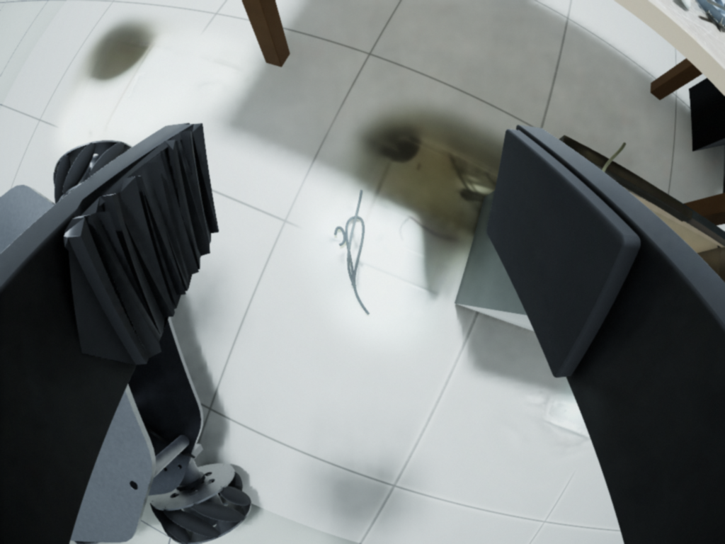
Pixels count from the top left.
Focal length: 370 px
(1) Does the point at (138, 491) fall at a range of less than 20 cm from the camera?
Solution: nope
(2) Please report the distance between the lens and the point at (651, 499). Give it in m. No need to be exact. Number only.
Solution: 0.03
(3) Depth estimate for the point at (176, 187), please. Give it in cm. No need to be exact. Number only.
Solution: 6
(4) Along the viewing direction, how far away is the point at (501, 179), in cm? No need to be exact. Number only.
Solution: 8
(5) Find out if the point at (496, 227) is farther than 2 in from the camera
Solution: yep
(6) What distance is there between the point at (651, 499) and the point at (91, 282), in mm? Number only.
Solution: 76
